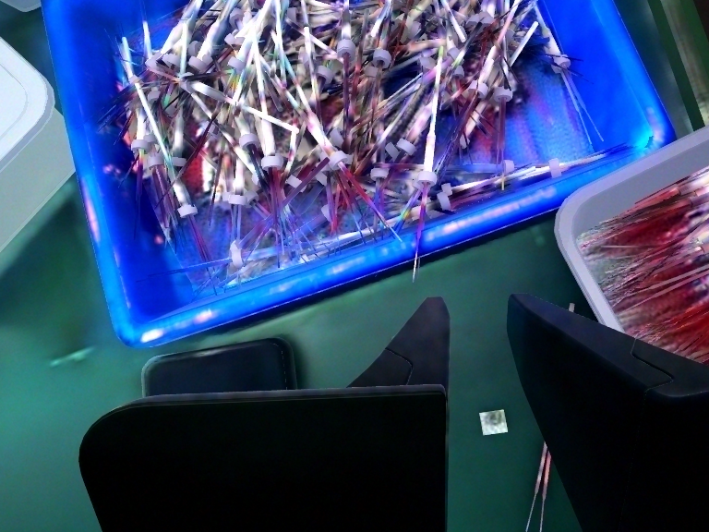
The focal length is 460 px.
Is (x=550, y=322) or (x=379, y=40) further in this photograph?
(x=379, y=40)

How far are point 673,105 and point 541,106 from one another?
7.5 centimetres

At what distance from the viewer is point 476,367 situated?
0.785ft

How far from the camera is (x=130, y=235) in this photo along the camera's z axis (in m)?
0.25

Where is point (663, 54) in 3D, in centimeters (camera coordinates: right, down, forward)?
(17.3, -11.8, 24.0)

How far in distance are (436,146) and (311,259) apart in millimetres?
92

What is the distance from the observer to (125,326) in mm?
232

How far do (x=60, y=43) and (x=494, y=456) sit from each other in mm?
317

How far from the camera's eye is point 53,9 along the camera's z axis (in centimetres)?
26.6

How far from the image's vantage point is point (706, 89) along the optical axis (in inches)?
8.68

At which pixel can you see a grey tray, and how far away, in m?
[636, 177], 0.174 m

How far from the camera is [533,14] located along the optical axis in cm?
24.2

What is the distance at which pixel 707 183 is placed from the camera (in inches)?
7.97

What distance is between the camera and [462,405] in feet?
0.78

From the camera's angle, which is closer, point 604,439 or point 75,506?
point 604,439

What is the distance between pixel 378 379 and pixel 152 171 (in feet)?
0.77

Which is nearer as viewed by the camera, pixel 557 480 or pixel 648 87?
pixel 648 87

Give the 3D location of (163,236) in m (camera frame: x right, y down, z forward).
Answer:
(-0.105, -0.016, 0.269)
